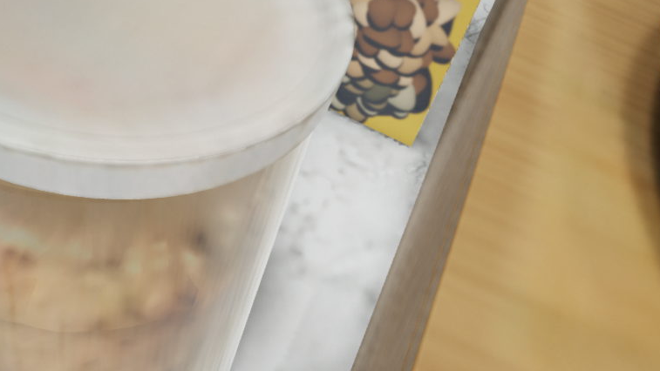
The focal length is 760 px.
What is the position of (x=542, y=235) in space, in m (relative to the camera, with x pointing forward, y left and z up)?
(0.148, -0.042, -0.010)

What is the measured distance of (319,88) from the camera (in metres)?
0.15

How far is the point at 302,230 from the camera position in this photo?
310 mm

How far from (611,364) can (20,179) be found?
0.343 ft

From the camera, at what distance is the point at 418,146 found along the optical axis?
1.193 ft

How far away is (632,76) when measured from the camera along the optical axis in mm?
198

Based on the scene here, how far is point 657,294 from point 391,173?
205 millimetres

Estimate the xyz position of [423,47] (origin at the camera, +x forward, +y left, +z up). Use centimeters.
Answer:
(32.3, -4.0, 5.9)

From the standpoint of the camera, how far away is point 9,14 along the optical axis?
5.52 inches

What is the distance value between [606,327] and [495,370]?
0.086 ft

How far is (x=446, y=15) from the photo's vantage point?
310 mm

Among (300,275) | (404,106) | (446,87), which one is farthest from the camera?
(446,87)

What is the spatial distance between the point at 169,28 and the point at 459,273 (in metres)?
0.07

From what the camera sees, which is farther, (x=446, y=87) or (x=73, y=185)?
(x=446, y=87)

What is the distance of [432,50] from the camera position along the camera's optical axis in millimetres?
323

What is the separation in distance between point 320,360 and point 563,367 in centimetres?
15.3

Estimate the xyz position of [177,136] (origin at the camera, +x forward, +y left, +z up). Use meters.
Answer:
(0.130, 0.026, 0.008)

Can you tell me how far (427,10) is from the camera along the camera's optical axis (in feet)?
1.02

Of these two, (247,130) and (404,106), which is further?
(404,106)

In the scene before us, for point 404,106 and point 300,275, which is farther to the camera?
point 404,106

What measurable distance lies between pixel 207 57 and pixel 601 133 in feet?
0.30

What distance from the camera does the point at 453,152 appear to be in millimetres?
234

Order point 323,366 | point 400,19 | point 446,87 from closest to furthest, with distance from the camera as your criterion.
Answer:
point 323,366
point 400,19
point 446,87
